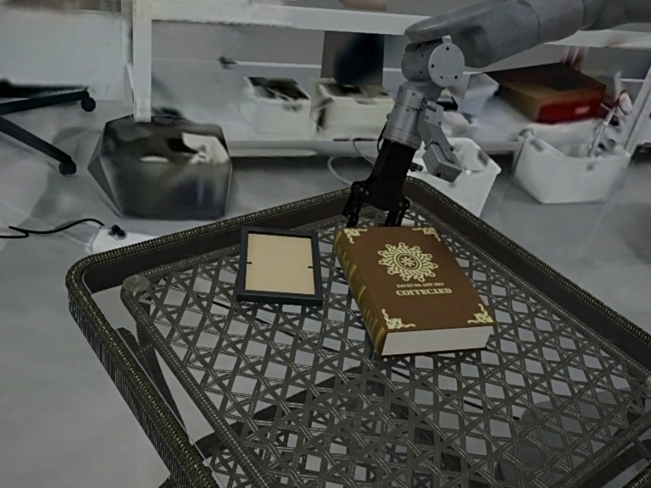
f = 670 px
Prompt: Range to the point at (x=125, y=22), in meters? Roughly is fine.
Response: about 2.5 metres

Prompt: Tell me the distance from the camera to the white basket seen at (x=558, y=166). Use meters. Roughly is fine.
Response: about 2.5 metres

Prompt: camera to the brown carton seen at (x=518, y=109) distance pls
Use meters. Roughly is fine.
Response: about 2.6 metres

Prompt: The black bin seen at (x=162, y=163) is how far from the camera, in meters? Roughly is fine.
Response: about 2.0 metres

